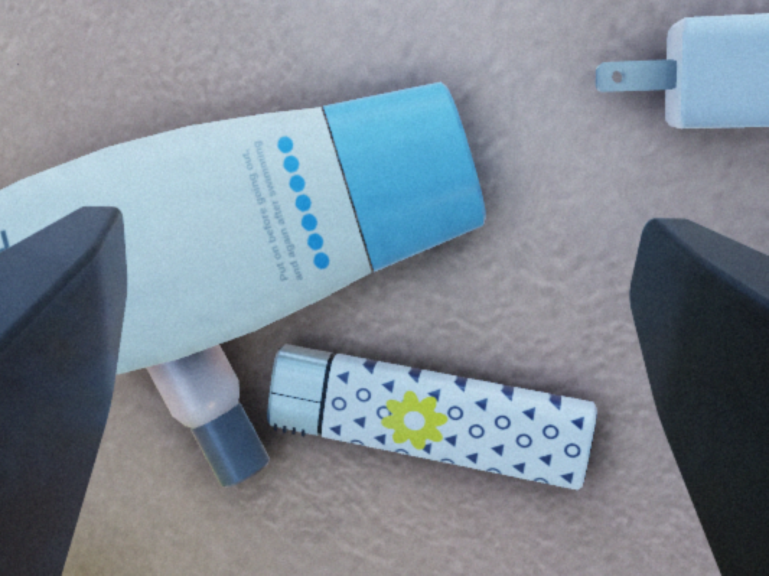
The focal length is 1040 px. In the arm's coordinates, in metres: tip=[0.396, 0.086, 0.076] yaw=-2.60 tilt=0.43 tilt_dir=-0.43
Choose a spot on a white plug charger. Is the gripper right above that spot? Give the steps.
White plug charger: at (696, 65)
Spot straight below the gripper: (483, 165)
Offset right in the image ≈ 0.045 m
Offset up in the image ≈ 0.026 m
Image right, in the arm's axes = (cos(yaw), sin(yaw)) = (cos(-2.60), sin(-2.60)) = (-0.857, -0.516)
Image up, in the arm's axes = (-sin(yaw), cos(yaw)) = (0.516, -0.857)
Move = offset right · image right + offset up · image up = 0.045 · (-0.857, -0.516) + 0.026 · (0.516, -0.857) = (-0.025, -0.046) m
New position = tip + move = (0.396, 0.086) + (-0.025, -0.046) = (0.371, 0.040) m
Distance to move = √((-0.025)² + (-0.046)²) = 0.052 m
Lined up (within 0.02 m)? 0.052 ≥ 0.02, so no
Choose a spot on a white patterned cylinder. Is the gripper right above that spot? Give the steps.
White patterned cylinder: at (463, 429)
Spot straight below the gripper: (483, 165)
Offset right in the image ≈ 0.000 m
Offset up in the image ≈ -0.066 m
Image right, in the arm's axes = (cos(yaw), sin(yaw)) = (cos(-2.60), sin(-2.60)) = (-0.857, -0.516)
Image up, in the arm's axes = (-sin(yaw), cos(yaw)) = (0.516, -0.857)
Move = offset right · image right + offset up · image up = 0.000 · (-0.857, -0.516) + (-0.066) · (0.516, -0.857) = (-0.034, 0.057) m
New position = tip + move = (0.396, 0.086) + (-0.034, 0.057) = (0.362, 0.143) m
Distance to move = √((-0.034)² + 0.057²) = 0.066 m
Lined up (within 0.02 m)? 0.066 ≥ 0.02, so no
